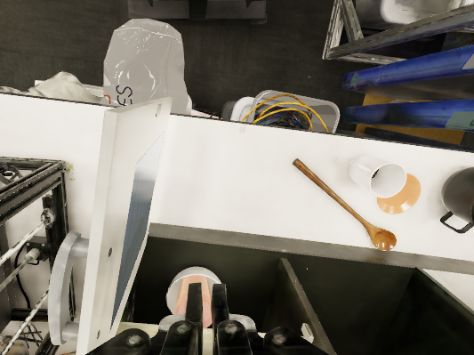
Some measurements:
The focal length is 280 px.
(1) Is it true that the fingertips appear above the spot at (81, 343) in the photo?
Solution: Yes.
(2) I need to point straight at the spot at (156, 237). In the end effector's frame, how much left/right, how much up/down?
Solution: To center the spot at (156, 237) on the tool axis, the gripper moves 10.3 cm left and 9.2 cm down.
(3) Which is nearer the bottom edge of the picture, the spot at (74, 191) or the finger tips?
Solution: The finger tips are nearer the bottom of the picture than the spot at (74, 191).
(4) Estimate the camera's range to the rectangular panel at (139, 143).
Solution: The camera is 23.2 cm from the rectangular panel at (139, 143).
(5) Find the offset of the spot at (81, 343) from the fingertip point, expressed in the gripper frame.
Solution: Looks like 8.8 cm left, 5.1 cm down and 3.1 cm forward.
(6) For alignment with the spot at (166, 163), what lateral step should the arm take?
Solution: About 8.9 cm left.
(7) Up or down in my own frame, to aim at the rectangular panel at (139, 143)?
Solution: Should be up.
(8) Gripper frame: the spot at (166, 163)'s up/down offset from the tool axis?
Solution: I'd say 5.1 cm up.
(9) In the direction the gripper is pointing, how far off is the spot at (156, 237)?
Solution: The spot at (156, 237) is 38.3 cm ahead.
